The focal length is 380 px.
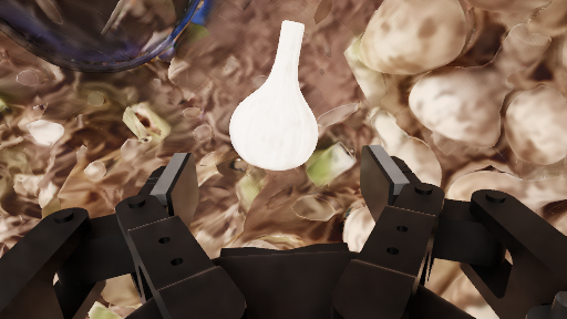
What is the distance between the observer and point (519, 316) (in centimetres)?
9.1

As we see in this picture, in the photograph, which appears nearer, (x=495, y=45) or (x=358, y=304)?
(x=358, y=304)

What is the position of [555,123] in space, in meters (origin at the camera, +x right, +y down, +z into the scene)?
(0.125, -0.017, 0.176)

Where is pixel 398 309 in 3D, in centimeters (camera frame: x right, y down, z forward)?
(1.8, 2.4, 6.2)

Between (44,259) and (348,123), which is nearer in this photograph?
(44,259)

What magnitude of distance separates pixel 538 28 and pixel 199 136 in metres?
0.18

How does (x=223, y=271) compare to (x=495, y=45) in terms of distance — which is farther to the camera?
(x=495, y=45)

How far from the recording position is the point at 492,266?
0.11m

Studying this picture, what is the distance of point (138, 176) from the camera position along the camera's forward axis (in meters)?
0.22

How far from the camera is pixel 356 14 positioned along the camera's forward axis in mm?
219

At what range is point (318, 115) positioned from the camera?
0.24 metres

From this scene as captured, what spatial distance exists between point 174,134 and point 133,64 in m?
0.04

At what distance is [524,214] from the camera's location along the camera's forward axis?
0.10 meters

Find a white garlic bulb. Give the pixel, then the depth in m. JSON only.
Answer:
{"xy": [278, 107], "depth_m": 0.189}

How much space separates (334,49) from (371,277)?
0.598 ft

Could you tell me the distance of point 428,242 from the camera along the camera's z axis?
82 millimetres

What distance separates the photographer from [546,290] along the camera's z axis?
0.08 metres

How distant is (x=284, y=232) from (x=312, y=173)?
41mm
